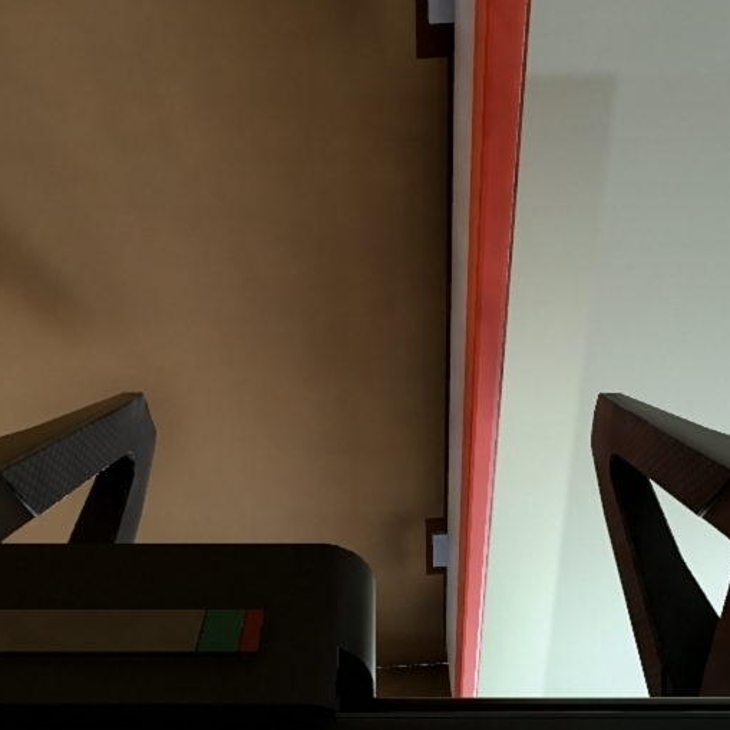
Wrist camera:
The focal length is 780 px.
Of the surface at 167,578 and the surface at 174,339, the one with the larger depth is the surface at 174,339.
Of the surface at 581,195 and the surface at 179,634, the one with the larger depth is the surface at 581,195.
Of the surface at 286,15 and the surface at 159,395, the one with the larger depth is the surface at 159,395.
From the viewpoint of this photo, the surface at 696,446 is 11.6 centimeters away.
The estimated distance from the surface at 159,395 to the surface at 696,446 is 11.5 centimeters.
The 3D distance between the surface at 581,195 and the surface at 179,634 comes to 101.3 centimeters.
